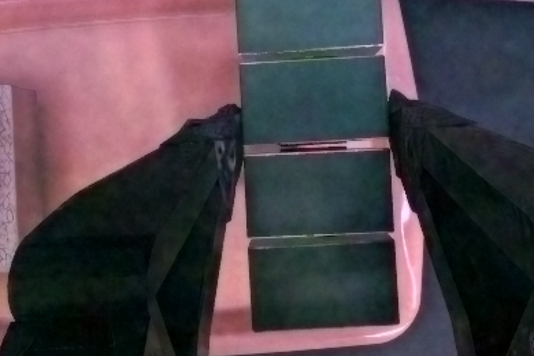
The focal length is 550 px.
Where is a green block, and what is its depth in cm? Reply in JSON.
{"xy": [352, 92], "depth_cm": 13.8}
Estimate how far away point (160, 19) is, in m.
0.232
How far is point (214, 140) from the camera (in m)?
0.122
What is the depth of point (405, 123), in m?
0.127
